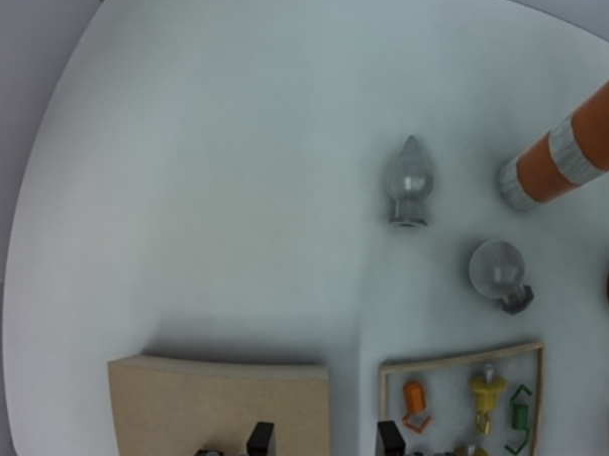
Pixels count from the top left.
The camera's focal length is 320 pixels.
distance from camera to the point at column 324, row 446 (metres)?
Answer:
~0.152 meters.
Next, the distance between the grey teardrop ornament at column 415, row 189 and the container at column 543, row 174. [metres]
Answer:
~0.090 meters.
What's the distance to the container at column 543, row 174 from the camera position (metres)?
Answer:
~0.164 meters.
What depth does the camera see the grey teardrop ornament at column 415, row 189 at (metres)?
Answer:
~0.192 meters.
